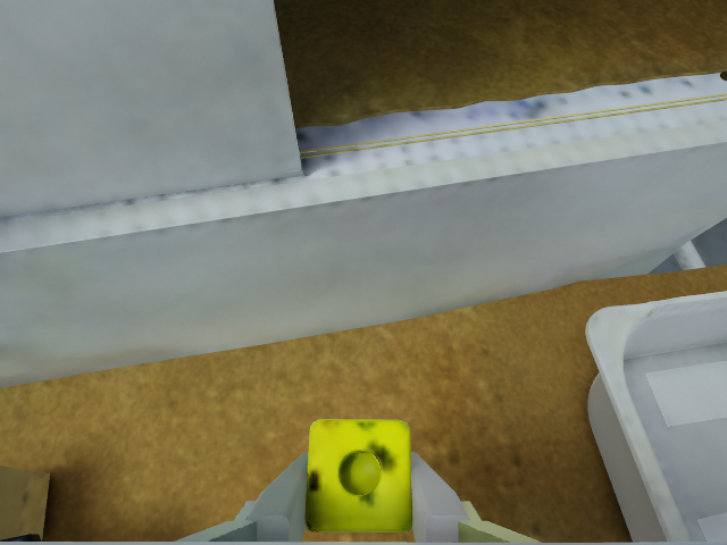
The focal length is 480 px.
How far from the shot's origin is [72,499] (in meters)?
0.42

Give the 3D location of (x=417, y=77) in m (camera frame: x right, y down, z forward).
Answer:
(0.036, -0.131, 0.324)

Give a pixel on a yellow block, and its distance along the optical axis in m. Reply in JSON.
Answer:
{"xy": [361, 478], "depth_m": 0.171}

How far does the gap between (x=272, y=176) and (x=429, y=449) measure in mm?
293

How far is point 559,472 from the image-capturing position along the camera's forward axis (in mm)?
430

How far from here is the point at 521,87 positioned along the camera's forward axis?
1.052 feet

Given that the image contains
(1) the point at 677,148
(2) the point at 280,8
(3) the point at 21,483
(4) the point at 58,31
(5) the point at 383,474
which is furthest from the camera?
(3) the point at 21,483

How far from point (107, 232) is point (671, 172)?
35.7cm

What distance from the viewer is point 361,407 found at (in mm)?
458

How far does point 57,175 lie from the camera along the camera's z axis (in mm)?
250

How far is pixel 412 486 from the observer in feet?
0.52

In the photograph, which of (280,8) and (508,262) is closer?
(280,8)

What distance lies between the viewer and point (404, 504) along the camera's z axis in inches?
6.25

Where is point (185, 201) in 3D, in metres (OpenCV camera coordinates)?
(-0.102, -0.041, 0.278)

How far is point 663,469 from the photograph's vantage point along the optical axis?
42.8cm

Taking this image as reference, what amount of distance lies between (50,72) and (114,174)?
65mm

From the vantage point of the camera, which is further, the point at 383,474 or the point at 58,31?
the point at 58,31

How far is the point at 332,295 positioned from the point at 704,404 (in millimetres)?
366
